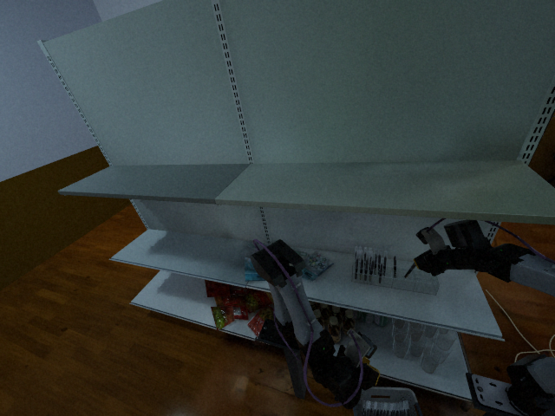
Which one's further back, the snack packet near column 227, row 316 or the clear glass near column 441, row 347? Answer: The snack packet
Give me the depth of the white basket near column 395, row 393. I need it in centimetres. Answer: 95.3 cm
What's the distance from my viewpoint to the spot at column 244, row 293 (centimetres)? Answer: 138.4 cm
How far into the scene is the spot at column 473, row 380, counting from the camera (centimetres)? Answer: 62.8 cm
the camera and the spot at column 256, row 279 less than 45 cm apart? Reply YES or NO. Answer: NO
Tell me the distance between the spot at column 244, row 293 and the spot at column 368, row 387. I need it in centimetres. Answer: 88.3 cm
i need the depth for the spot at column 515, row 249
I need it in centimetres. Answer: 51.5 cm
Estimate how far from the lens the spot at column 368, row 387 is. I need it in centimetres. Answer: 61.8 cm
